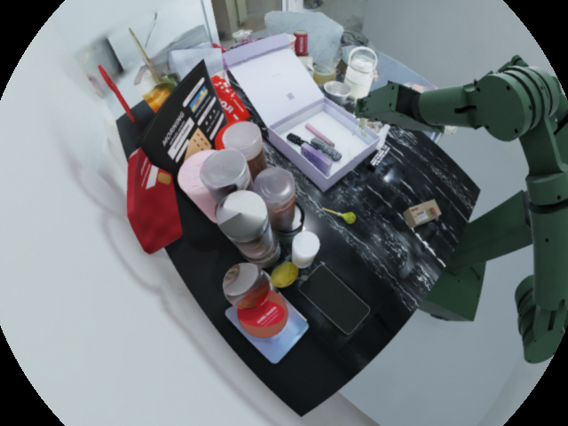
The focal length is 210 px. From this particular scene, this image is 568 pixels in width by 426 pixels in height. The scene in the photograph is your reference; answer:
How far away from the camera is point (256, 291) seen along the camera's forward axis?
32.6 cm

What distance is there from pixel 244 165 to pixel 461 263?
1026mm

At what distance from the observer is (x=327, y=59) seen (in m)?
0.749

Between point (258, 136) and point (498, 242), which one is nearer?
point (258, 136)

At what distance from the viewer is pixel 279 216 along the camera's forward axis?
335 millimetres

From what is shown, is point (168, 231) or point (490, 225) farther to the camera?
point (490, 225)

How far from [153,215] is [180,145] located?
0.139m

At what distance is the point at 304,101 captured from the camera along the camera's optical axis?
22.22 inches

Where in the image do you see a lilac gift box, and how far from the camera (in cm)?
(280, 87), 53.3 cm

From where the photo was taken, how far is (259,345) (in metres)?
0.349

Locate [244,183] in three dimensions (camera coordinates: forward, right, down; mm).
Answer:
(263, -50, -38)

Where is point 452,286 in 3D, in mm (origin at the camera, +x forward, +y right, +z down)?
(781, 851, 371)

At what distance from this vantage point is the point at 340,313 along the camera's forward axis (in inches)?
15.79

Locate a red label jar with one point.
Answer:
[278, 312]

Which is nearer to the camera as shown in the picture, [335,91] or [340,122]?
[340,122]

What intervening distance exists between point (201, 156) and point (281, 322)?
1.121ft

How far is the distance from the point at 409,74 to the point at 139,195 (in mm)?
1024

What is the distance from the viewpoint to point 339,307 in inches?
16.01

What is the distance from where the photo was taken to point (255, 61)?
497 mm
